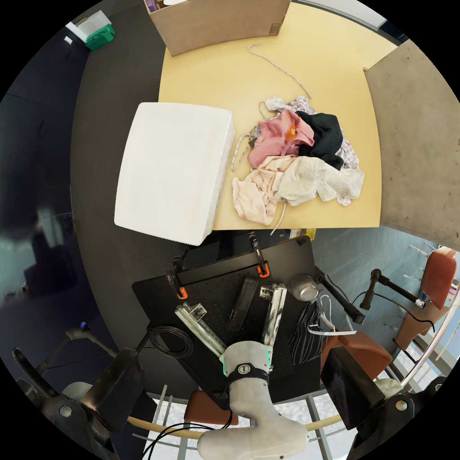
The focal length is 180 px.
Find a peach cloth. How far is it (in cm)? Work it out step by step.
Pixel: (262, 206)
Endpoints: (245, 219), (270, 156)
Size in the image = √((270 - 245)² + (219 - 156)²) = 68 px
True size ≈ 21.0 cm
Distance = focal length × true size / size in the image = 180 × 21.0 / 68 = 55.6 cm
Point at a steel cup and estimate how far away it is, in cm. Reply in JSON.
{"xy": [302, 289], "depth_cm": 47.1}
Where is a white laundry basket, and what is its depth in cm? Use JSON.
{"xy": [199, 144], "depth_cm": 41.2}
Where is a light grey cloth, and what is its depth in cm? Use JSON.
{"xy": [307, 169], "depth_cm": 45.0}
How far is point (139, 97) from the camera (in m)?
1.129
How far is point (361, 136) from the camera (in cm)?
52.8
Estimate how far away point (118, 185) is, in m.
0.425
